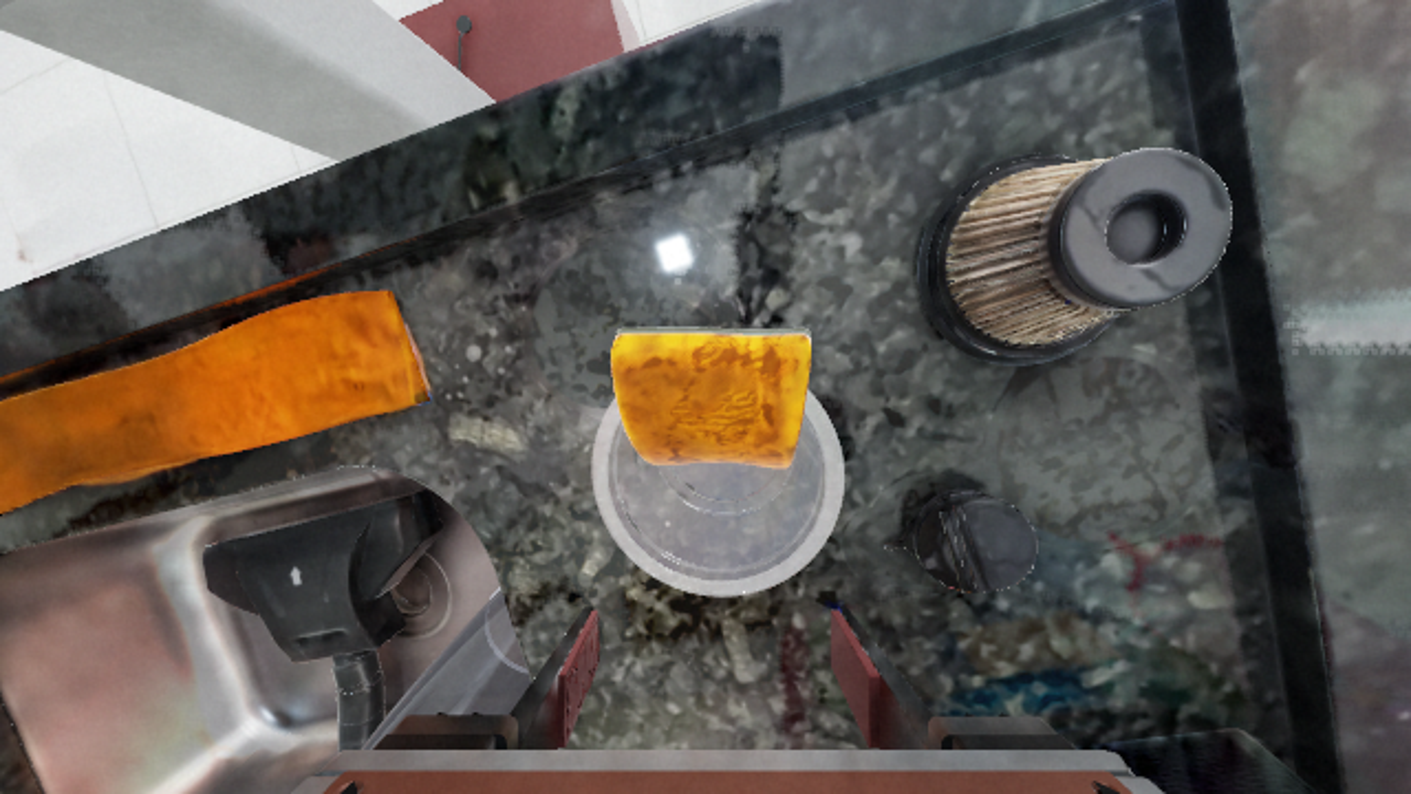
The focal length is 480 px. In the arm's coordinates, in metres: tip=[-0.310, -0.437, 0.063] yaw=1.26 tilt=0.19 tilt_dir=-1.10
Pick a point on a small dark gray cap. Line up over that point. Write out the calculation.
Small dark gray cap: pixel (964, 543)
Going straight down, the gripper lands at: (723, 594)
Offset right in the image ≈ 0.111 m
Offset up in the image ≈ 0.014 m
Image right, in the arm's axes = (cos(yaw), sin(yaw)) = (cos(1.26), sin(1.26)) = (0.306, 0.952)
Image up, in the arm's axes = (-sin(yaw), cos(yaw)) = (-0.952, 0.306)
Move = offset right * image right + offset up * image up = 0.111 * (0.306, 0.952) + 0.014 * (-0.952, 0.306) = (0.021, 0.110) m
Goal = tip + move = (-0.310, -0.437) + (0.021, 0.110) = (-0.289, -0.327) m
Distance to move = sqrt(0.021^2 + 0.110^2) = 0.112 m
Lined up already (within 0.02 m)? 0.112 >= 0.02, so no
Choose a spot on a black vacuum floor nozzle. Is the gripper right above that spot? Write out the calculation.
Black vacuum floor nozzle: pixel (325, 574)
Going straight down, the gripper lands at: (723, 594)
Offset right in the image ≈ -0.386 m
Offset up in the image ≈ -0.106 m (measured in the arm's xy plane; from this camera angle, the point appears above the landing spot)
Image right, in the arm's axes = (cos(yaw), sin(yaw)) = (cos(1.26), sin(1.26)) = (0.306, 0.952)
Image up, in the arm's axes = (-sin(yaw), cos(yaw)) = (-0.952, 0.306)
Move = offset right * image right + offset up * image up = -0.386 * (0.306, 0.952) + (-0.106) * (-0.952, 0.306) = (-0.017, -0.400) m
Goal = tip + move = (-0.310, -0.437) + (-0.017, -0.400) = (-0.327, -0.837) m
Distance to move = sqrt((-0.017)^2 + (-0.400)^2) = 0.400 m
Lined up (within 0.02 m)? 0.400 >= 0.02, so no
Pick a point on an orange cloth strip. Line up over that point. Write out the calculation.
Orange cloth strip: pixel (188, 391)
Going straight down, the gripper lands at: (723, 594)
Offset right in the image ≈ -0.338 m
Offset up in the image ≈ 0.078 m
Image right, in the arm's axes = (cos(yaw), sin(yaw)) = (cos(1.26), sin(1.26)) = (0.306, 0.952)
Image up, in the arm's axes = (-sin(yaw), cos(yaw)) = (-0.952, 0.306)
Move = offset right * image right + offset up * image up = -0.338 * (0.306, 0.952) + 0.078 * (-0.952, 0.306) = (-0.178, -0.298) m
Goal = tip + move = (-0.310, -0.437) + (-0.178, -0.298) = (-0.488, -0.735) m
Distance to move = sqrt((-0.178)^2 + (-0.298)^2) = 0.347 m
Lined up already (within 0.02 m)? 0.347 >= 0.02, so no
